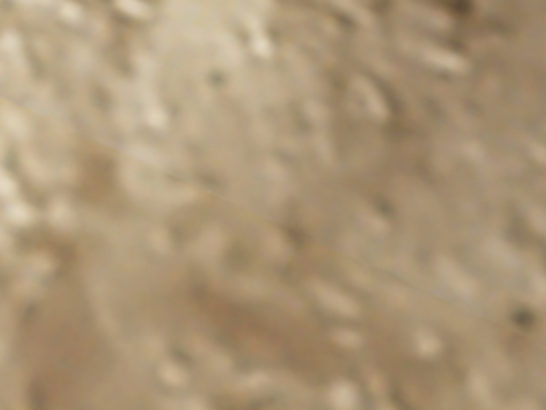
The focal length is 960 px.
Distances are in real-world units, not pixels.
[request] I want to know how far point (506, 159) is from point (535, 241). Use a full sentence.
[reply] The segment joining point (506, 159) and point (535, 241) has a length of 0.013 m.
[request] How far from the camera would you say point (506, 159) is? Use a full sentence.
[reply] Point (506, 159) lies at roughly 0.149 m from the camera.
[request] Work out how far point (210, 5) is from point (181, 139). Use a full sentence.
[reply] Measured point to point, point (210, 5) and point (181, 139) are 0.023 m apart.
[request] I need to know if point (181, 139) is closer than 0.09 m to the camera. Yes or no?
[reply] no
[request] Distance of point (506, 285) from the lens? Use a full sentence.
[reply] In camera coordinates, point (506, 285) has a depth of 0.142 m.
[request] Camera-to-point (306, 377) range? Use a full sentence.
[reply] Measured from the camera, point (306, 377) is 0.135 m away.
[request] I'd like the distance from the camera to point (187, 8). Use a full sentence.
[reply] Point (187, 8) is at a depth of 0.153 m.
